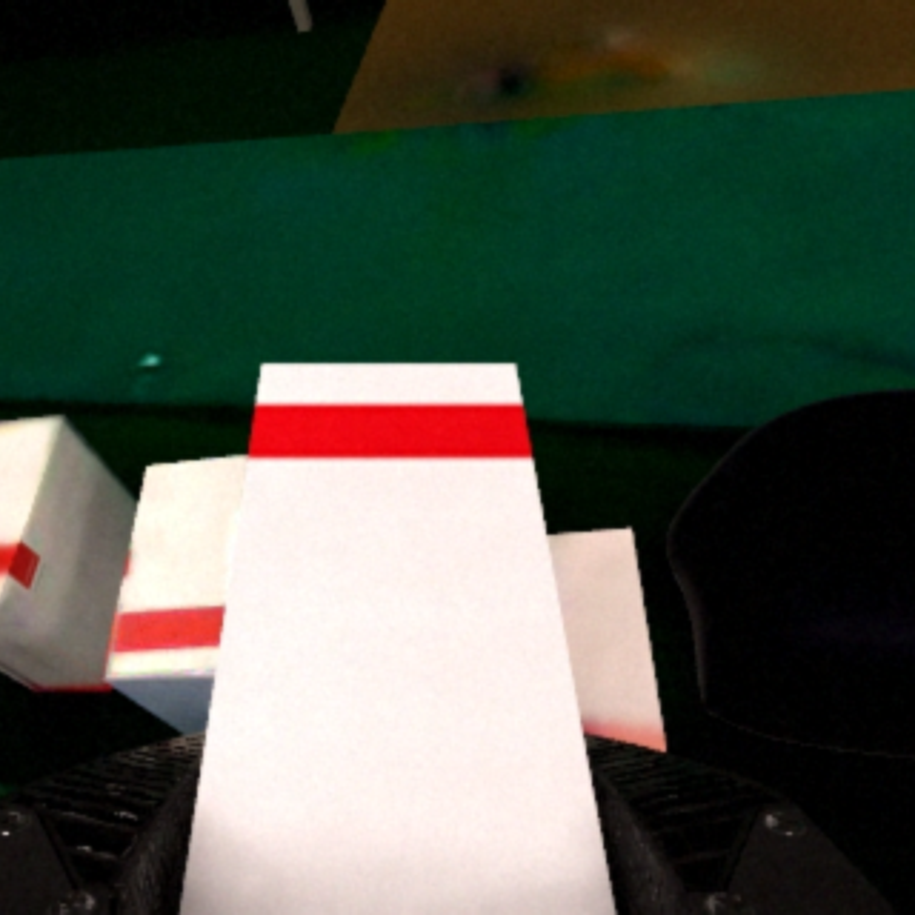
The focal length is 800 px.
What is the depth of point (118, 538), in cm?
57.0
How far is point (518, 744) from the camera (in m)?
0.130
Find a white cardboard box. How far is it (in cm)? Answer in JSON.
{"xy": [364, 724], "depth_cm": 13.2}
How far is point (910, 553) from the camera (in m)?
0.369
